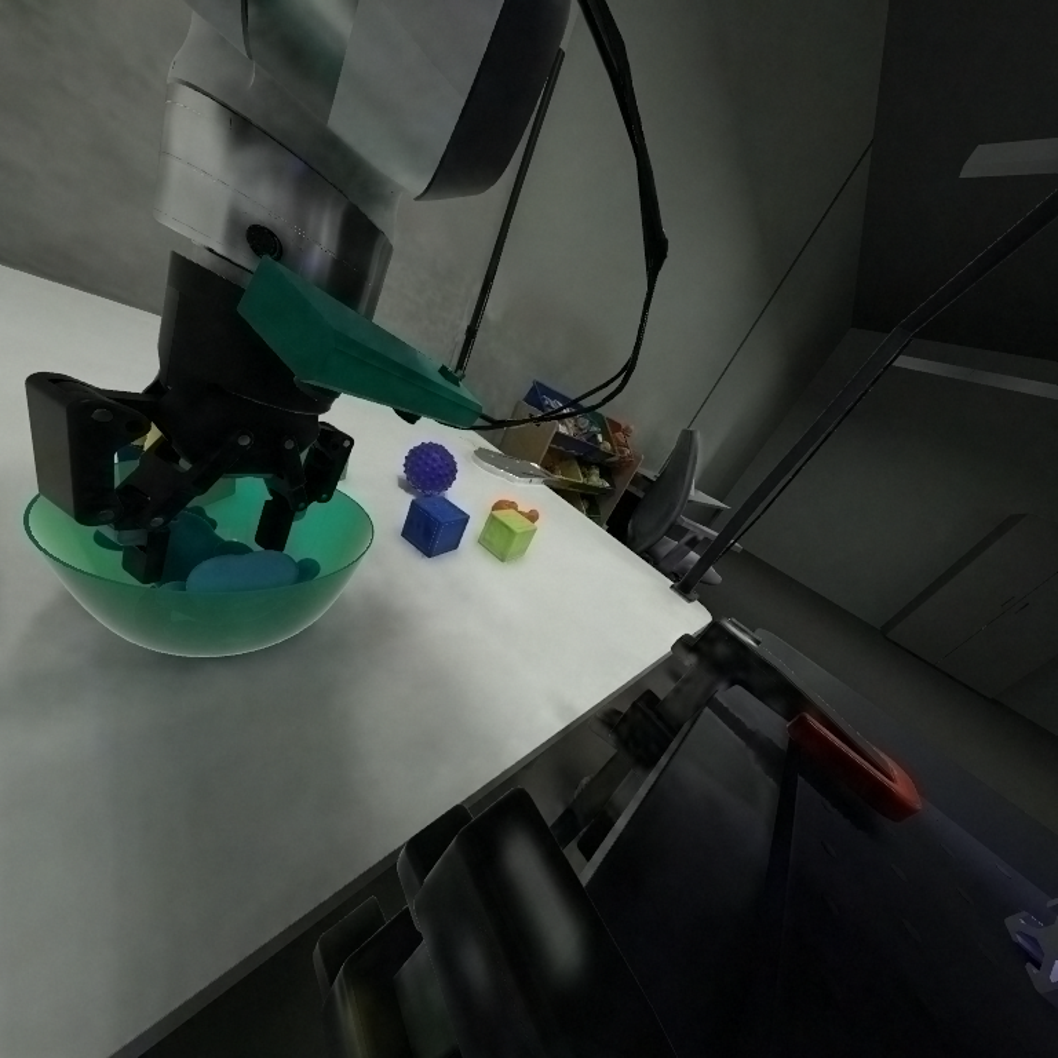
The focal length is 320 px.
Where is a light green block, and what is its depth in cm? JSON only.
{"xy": [499, 529], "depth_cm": 44.5}
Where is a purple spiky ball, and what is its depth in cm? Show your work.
Position in the image: (441, 469)
Edges: (418, 445), (441, 491)
Size in pixels = √((441 − 418)² + (491 − 445)²) = 51 px
Actual size ≈ 8.0 cm
Depth = focal length × actual size ÷ size in pixels = 320 × 8.0 ÷ 51 = 50.2 cm
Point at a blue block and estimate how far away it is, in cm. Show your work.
Position in the image: (444, 533)
Edges: (406, 515), (461, 537)
Size in pixels = √((461 − 406)² + (537 − 515)²) = 59 px
Actual size ≈ 7.3 cm
Depth = focal length × actual size ÷ size in pixels = 320 × 7.3 ÷ 59 = 39.6 cm
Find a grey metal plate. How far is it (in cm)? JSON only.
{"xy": [499, 463], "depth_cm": 84.2}
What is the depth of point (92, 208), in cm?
64.9
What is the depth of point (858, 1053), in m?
0.079
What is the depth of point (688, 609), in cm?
58.4
